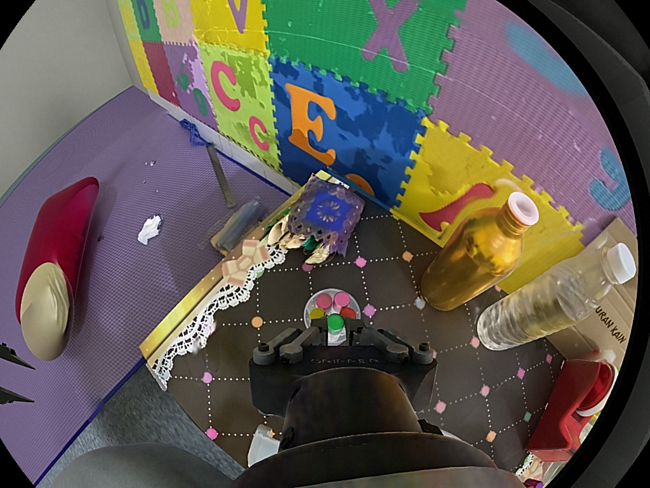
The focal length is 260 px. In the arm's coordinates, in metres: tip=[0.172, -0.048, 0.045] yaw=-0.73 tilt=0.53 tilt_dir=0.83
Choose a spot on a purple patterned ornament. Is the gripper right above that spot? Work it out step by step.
Purple patterned ornament: at (306, 222)
Spot straight below the gripper: (334, 319)
Offset right in the image ≈ -0.035 m
Offset up in the image ≈ 0.146 m
Image right, in the arm's axes = (cos(yaw), sin(yaw)) = (cos(-0.73), sin(-0.73)) = (0.745, -0.667)
Image up, in the arm's axes = (-sin(yaw), cos(yaw)) = (0.667, 0.745)
Move = offset right × image right + offset up × image up = -0.035 × (0.745, -0.667) + 0.146 × (0.667, 0.745) = (0.071, 0.132) m
Goal = tip + move = (0.172, -0.048) + (0.071, 0.132) = (0.243, 0.084) m
Distance to move = √(0.071² + 0.132²) = 0.150 m
Lined up (within 0.02 m)? 0.150 ≥ 0.02, so no
